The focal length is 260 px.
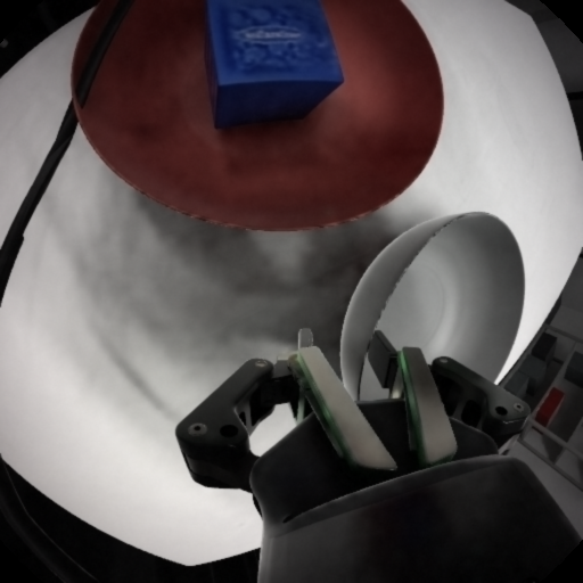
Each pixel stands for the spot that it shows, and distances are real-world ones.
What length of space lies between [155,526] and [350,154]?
424mm

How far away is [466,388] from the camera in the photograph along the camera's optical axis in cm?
9.7

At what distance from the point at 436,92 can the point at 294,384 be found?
167mm

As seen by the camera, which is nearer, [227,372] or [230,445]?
[230,445]

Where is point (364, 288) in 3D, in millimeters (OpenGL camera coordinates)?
(38, 1, -135)

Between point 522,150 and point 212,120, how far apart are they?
366 mm

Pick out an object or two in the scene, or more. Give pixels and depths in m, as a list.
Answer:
- blue cube (254, 64): 0.076 m

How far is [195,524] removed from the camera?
0.213 meters

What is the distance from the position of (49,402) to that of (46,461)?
0.322ft

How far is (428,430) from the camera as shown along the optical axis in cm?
6.2

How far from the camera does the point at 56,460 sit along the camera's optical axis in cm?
14.5

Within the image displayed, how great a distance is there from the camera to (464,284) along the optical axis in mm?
202

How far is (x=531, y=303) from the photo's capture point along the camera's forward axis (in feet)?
0.967

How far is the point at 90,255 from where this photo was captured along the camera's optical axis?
0.127m

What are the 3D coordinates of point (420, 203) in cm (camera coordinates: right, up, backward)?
(10.2, 7.0, -18.3)

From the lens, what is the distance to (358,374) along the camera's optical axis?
0.120m

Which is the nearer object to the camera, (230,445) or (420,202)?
(230,445)

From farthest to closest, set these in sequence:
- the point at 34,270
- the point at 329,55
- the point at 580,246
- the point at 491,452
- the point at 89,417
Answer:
the point at 580,246 > the point at 89,417 > the point at 34,270 > the point at 329,55 > the point at 491,452
